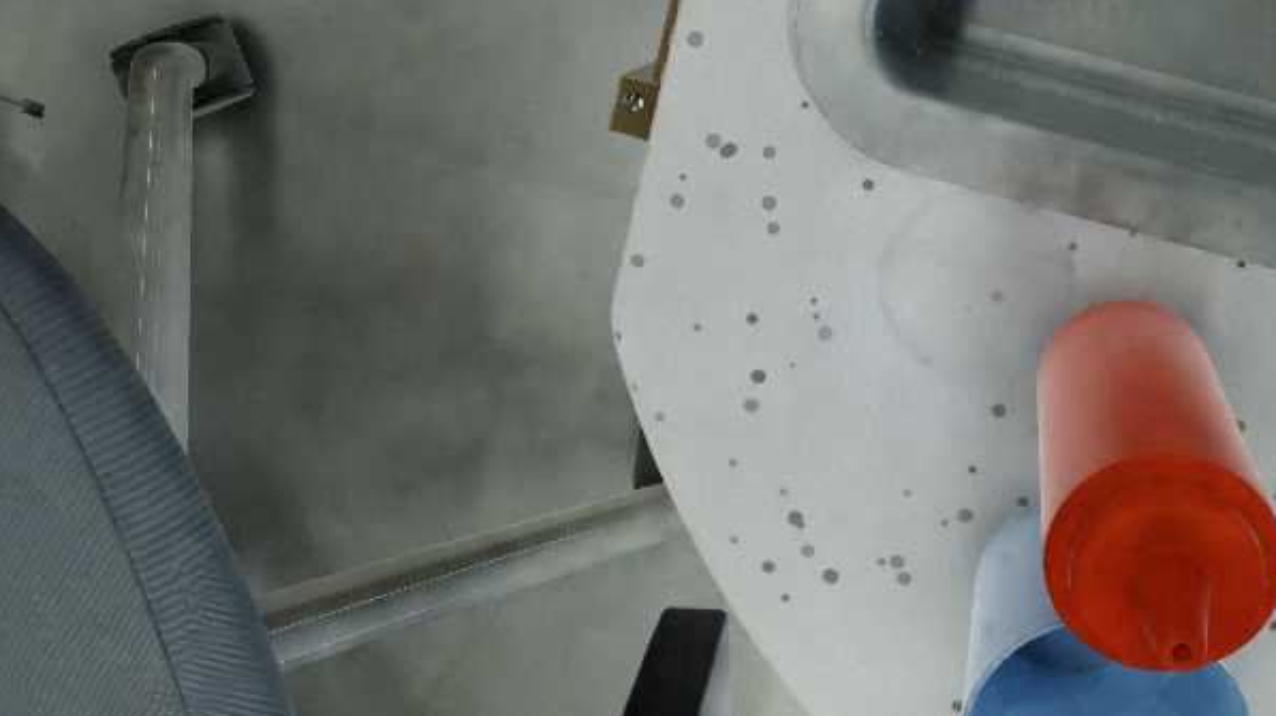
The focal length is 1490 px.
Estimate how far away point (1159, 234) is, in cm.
29.2
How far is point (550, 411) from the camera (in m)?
0.911
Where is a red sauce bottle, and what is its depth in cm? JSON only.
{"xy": [1165, 514], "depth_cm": 20.9}
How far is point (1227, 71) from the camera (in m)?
0.351
